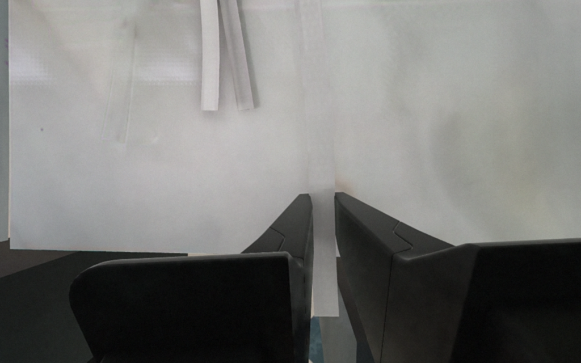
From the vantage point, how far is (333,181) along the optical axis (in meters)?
0.103

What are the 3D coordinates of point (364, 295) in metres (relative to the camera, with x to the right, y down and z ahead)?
(0.020, 0.031, 0.079)

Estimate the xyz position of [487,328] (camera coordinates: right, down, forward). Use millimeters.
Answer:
(27, 20, 40)

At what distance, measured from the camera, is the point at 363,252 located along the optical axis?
76 millimetres

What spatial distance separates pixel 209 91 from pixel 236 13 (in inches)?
1.86

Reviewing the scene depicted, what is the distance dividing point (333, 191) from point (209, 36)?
115 mm

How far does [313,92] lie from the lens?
0.101 metres

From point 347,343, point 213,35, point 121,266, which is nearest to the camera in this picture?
point 121,266

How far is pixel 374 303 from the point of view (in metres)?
0.072

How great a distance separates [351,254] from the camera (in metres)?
0.086

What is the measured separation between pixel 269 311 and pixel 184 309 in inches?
0.44

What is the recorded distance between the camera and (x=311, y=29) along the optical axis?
0.325ft

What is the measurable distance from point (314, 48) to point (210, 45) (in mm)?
83

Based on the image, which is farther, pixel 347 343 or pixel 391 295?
pixel 347 343

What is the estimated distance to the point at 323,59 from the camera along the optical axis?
0.099m

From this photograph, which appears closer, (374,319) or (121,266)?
(121,266)

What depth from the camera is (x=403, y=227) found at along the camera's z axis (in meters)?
0.072

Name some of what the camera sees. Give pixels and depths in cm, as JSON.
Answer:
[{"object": "white strip", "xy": [313, 76], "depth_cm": 10.0}]
